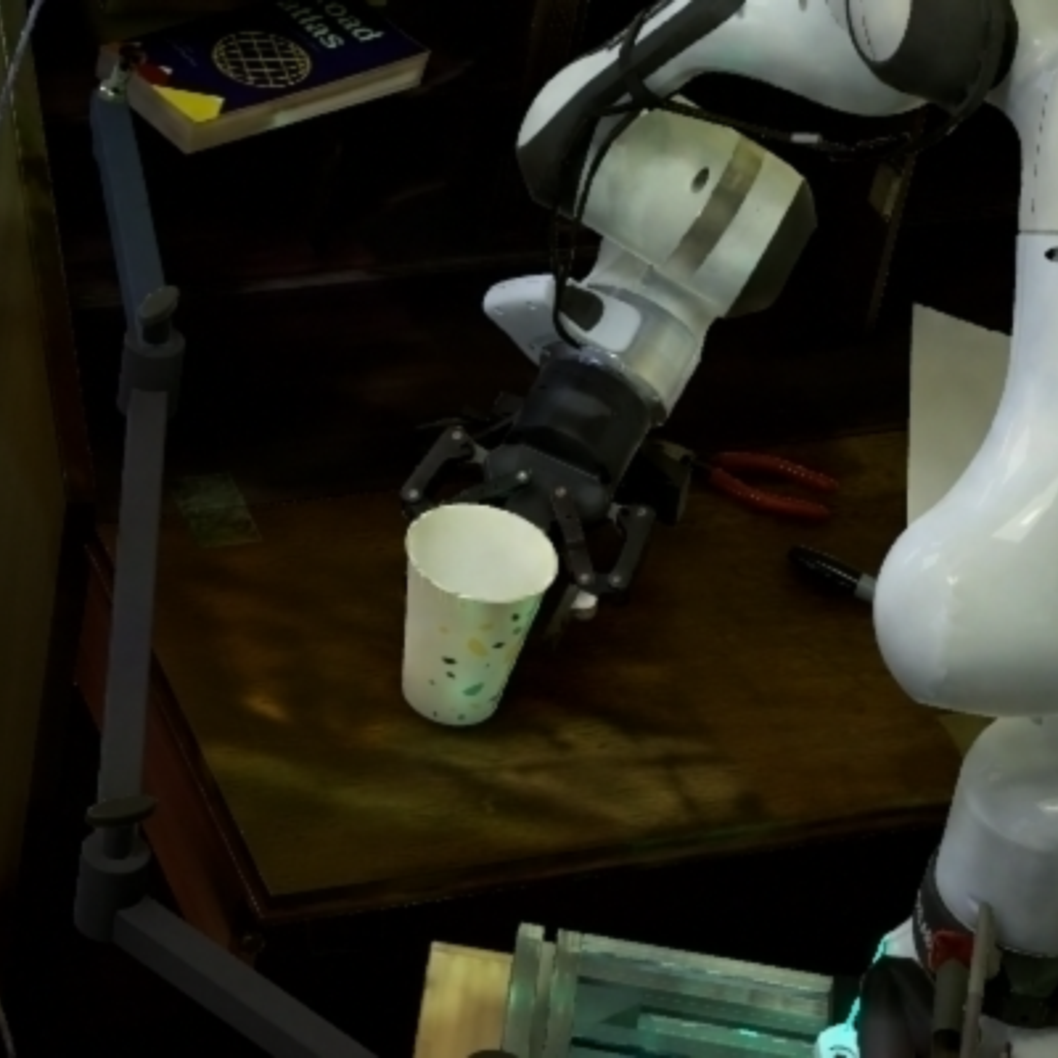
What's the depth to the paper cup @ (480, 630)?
roughly 9.1 ft
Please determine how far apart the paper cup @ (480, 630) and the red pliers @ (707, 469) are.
roughly 1.1 ft
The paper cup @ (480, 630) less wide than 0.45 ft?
yes
